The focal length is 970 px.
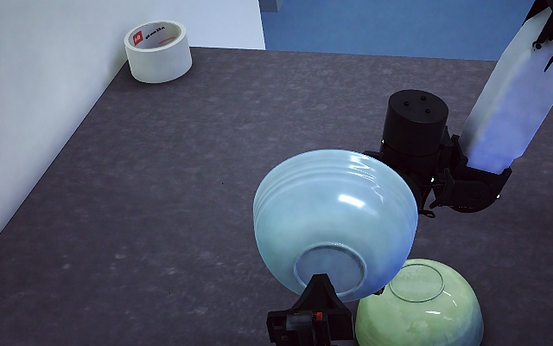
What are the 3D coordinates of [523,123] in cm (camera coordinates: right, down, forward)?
(25.0, -5.0, 98.7)

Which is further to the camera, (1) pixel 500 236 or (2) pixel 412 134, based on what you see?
(1) pixel 500 236

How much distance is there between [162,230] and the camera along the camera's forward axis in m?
1.322

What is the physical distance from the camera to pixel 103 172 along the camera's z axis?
1443 mm

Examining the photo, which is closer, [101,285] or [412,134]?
[412,134]

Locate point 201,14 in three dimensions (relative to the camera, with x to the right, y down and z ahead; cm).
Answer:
(-15.5, -32.8, 201.5)

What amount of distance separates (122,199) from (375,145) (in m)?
0.373

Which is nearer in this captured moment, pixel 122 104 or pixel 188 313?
pixel 188 313

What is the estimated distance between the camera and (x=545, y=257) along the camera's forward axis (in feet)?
3.918

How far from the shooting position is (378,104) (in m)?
1.498

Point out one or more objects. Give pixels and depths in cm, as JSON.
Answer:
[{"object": "blue bowl", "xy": [315, 201], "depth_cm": 80.0}]

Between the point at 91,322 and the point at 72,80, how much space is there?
473 mm

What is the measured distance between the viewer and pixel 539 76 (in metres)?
0.954

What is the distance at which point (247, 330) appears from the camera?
1.157 m

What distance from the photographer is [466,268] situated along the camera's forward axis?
1195mm

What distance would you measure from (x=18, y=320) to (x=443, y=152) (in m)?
0.576

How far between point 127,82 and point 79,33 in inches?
5.29

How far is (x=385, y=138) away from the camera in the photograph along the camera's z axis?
1008 millimetres
